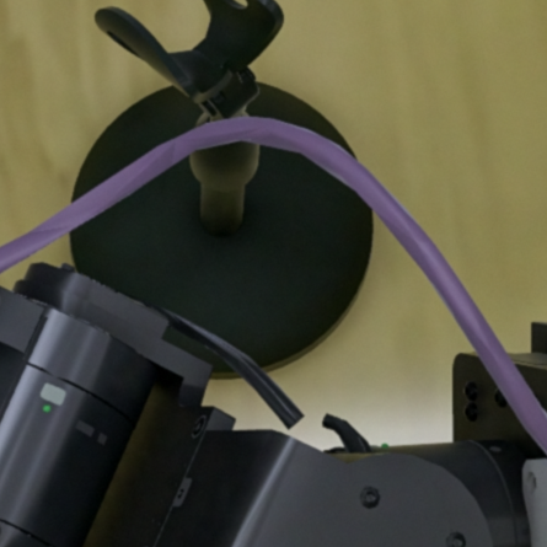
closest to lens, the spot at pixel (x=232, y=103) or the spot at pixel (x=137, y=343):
spot at pixel (x=137, y=343)
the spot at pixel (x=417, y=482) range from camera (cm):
93.4
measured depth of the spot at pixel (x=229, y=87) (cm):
120.9
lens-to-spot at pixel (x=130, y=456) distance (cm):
100.4
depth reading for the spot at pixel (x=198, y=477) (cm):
95.2
